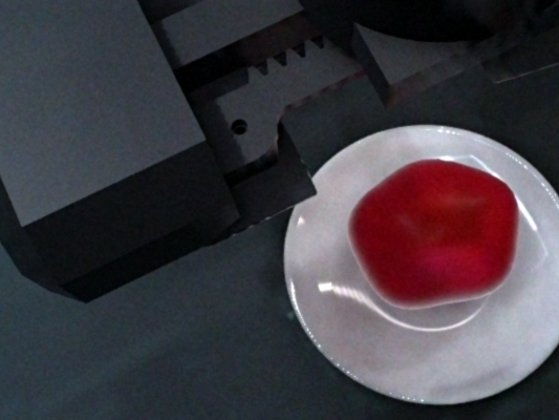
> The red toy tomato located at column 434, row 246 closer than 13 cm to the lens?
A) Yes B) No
B
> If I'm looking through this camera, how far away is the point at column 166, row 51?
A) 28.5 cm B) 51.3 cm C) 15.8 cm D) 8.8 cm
C
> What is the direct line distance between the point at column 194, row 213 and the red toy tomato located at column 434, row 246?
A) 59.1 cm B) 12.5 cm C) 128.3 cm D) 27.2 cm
B
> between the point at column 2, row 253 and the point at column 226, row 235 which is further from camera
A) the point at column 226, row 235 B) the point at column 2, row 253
B
